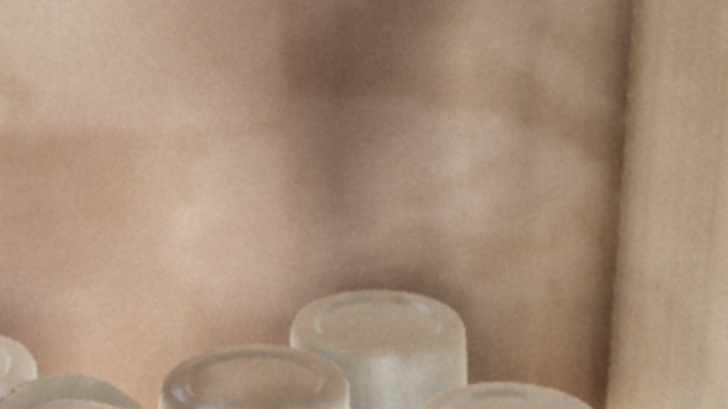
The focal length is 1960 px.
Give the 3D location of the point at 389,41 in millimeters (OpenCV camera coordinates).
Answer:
(4, -24, 291)

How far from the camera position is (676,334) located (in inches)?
10.62

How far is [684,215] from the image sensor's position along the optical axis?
26.4 cm

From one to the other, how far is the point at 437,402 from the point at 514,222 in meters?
0.049

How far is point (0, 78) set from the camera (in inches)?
11.36

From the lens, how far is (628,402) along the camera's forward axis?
0.987ft

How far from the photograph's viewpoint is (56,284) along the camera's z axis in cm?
30.1

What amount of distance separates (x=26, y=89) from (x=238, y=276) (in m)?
0.044

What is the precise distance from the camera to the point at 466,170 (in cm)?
30.0

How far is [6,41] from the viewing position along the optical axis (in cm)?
28.6

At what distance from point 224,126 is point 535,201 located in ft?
0.162

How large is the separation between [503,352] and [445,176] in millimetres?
32

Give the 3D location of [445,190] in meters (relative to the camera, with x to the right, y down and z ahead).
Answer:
(0.012, -0.002, 0.301)

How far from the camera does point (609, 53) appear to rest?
29.5cm

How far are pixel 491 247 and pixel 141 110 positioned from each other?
0.191ft

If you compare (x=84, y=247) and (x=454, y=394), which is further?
(x=84, y=247)

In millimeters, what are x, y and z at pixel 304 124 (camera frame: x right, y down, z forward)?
(-9, -12, 295)

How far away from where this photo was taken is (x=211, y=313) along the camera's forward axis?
0.305 m

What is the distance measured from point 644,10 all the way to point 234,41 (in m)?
0.060
